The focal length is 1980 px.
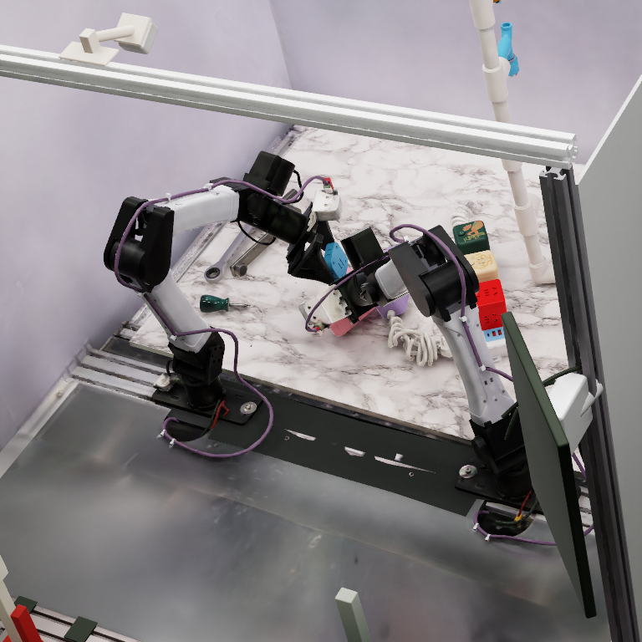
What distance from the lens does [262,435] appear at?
3350 millimetres

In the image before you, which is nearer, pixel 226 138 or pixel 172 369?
pixel 172 369

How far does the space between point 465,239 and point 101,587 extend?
89.6 centimetres

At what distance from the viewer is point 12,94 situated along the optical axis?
3336 millimetres

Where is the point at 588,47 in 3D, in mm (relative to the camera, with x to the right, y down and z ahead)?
(481, -493, 3568)

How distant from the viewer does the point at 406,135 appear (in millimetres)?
2320

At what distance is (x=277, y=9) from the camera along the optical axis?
3926mm

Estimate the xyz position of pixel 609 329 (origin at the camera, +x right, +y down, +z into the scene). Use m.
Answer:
(0.359, 0.011, 2.468)

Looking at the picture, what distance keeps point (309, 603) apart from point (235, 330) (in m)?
0.670

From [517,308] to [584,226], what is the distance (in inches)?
46.57

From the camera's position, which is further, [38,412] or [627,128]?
[38,412]

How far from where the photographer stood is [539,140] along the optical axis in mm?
2236

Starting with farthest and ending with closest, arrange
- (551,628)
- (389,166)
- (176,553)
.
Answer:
(389,166) > (176,553) > (551,628)

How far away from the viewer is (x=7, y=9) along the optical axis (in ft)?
10.775

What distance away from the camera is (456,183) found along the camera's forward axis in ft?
12.419

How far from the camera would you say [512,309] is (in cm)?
350.1

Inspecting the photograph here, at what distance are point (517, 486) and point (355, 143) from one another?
1035 millimetres
